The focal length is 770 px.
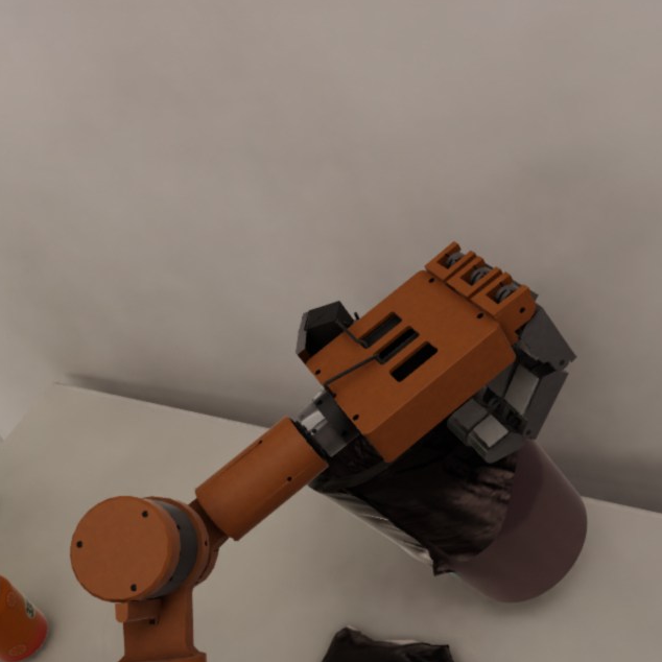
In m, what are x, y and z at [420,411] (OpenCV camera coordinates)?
(0.063, 0.057, 0.538)

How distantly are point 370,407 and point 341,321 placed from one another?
0.342ft

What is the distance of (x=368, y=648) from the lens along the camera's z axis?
2.707 feet

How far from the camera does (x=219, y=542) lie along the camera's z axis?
22.54 inches

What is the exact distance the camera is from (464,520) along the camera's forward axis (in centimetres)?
70.6

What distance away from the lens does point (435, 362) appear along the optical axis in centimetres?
54.2

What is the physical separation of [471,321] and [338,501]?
0.242 metres

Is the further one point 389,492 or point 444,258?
point 389,492

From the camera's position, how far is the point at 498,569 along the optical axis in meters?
0.756

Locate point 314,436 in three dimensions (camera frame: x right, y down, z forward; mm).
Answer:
(-12, 77, 563)

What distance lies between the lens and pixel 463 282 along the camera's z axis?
22.91 inches

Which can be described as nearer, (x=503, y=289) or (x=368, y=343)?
(x=503, y=289)

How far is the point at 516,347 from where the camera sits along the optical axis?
2.068ft

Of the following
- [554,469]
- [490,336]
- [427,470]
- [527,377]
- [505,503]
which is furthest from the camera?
[554,469]

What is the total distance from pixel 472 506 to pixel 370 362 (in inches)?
8.25

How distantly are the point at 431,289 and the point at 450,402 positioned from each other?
4.02 inches

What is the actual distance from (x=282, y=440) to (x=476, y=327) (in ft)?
0.532

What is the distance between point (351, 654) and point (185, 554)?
401 mm

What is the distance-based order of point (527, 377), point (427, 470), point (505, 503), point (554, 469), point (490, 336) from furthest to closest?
point (554, 469), point (505, 503), point (427, 470), point (527, 377), point (490, 336)

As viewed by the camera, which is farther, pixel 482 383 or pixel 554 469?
pixel 554 469

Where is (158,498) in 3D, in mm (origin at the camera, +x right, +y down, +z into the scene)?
(-120, 117, 543)

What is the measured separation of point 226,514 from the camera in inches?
21.83

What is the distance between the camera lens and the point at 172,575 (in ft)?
1.621
